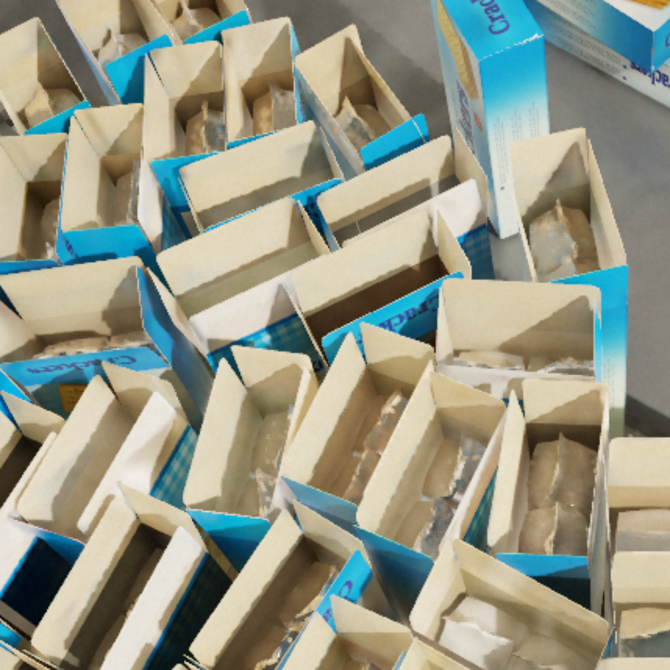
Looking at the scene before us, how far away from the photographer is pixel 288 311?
912mm

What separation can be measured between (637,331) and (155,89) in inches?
18.60

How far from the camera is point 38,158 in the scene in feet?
3.308

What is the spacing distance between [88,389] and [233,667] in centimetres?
21.0

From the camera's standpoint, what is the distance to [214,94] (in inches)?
41.38

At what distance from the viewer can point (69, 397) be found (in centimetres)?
95.2

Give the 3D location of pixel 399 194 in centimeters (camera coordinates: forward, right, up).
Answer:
(95.1, 4.9, 10.4)

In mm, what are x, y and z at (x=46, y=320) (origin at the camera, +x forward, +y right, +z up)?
(966, -215, 9)

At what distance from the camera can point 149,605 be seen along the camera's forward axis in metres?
0.784

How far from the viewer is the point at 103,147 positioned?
1.026m

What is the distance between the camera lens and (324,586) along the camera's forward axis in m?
0.814

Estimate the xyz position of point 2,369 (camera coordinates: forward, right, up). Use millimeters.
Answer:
(895, -229, -25)

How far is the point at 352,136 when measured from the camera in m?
1.018

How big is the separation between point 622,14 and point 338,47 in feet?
1.114

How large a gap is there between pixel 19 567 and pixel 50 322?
0.199 m

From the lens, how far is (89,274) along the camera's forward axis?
92.1cm
